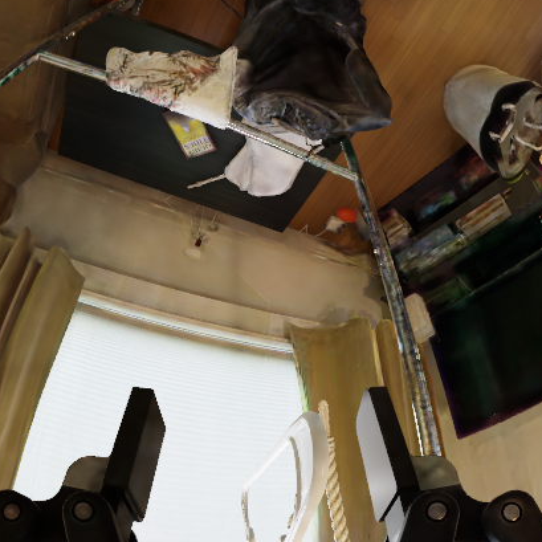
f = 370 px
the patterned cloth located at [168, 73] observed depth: 625 millimeters
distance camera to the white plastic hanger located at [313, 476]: 133 millimeters
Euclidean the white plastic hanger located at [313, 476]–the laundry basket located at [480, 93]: 1564 millimeters
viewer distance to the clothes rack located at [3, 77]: 399 millimeters
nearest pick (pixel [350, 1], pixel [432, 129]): pixel [350, 1]
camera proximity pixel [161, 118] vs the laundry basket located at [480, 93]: pixel [161, 118]
